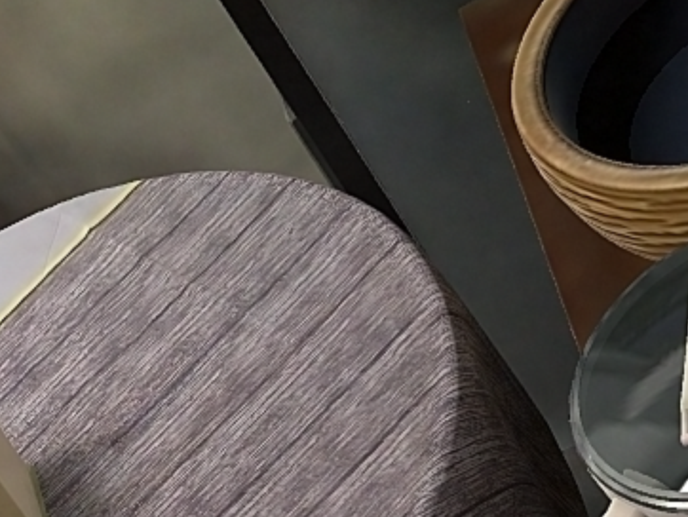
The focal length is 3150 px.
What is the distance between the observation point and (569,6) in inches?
107.41

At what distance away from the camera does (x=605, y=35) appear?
2761mm

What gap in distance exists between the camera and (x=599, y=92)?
273.8 cm

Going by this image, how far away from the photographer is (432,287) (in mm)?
2778

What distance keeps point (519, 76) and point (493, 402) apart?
0.941 ft

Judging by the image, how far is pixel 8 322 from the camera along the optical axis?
3.015 metres

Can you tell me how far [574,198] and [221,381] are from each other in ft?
1.346

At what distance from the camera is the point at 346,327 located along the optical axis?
2.790 m

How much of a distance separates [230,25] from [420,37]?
0.411 metres

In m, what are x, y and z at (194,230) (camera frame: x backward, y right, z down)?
(-2.982, -0.141, -0.026)

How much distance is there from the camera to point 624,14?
277.0 centimetres

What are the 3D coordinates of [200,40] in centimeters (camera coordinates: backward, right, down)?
(-362.8, -16.5, -25.0)

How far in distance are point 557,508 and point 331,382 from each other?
0.282 metres

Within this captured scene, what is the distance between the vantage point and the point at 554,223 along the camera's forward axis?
276.8 centimetres

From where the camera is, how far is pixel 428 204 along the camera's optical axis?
3.419 meters

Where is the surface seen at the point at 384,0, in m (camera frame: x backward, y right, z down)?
(-3.241, 0.042, -0.265)

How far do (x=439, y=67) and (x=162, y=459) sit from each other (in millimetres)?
701
